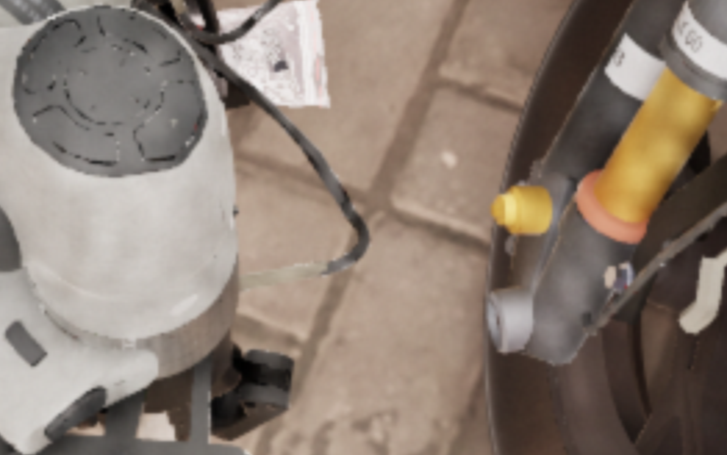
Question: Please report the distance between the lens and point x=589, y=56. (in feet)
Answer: 3.6 ft

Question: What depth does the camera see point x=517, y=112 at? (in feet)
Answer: 4.2 ft

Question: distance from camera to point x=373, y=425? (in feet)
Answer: 3.9 ft

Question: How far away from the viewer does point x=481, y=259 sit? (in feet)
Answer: 4.1 ft

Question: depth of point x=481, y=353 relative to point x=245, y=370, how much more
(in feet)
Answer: 0.7 ft

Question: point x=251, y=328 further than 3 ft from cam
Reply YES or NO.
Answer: YES

